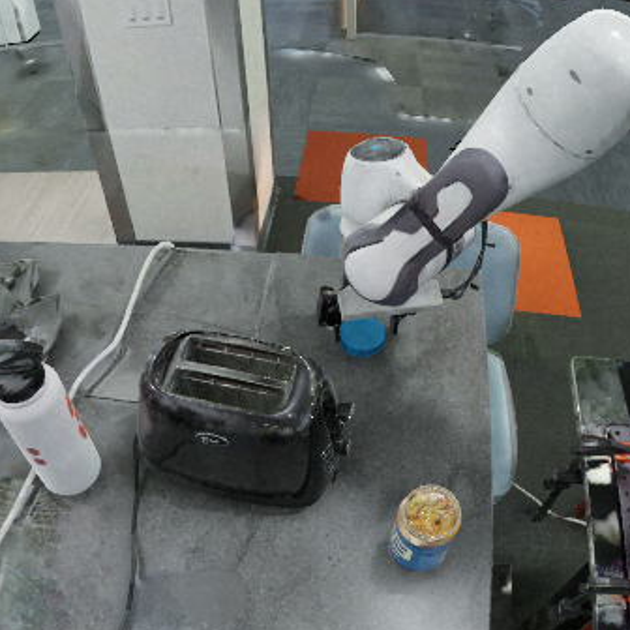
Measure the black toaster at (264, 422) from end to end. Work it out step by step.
Physical span ≈ 27.7 cm
Endpoints: (136, 397), (350, 440)
Span in the image = √((350 - 136)² + (440 - 397)²) = 218 px
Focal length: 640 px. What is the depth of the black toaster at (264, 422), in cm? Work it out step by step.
Depth = focal length × physical span / span in the image = 640 × 27.7 / 218 = 81.3 cm
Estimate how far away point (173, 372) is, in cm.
77.0
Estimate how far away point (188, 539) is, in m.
0.819
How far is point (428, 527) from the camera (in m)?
0.692
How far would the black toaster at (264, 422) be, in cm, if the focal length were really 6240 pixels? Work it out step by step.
Depth = focal length × physical span / span in the image = 6240 × 27.7 / 218 = 792.9 cm
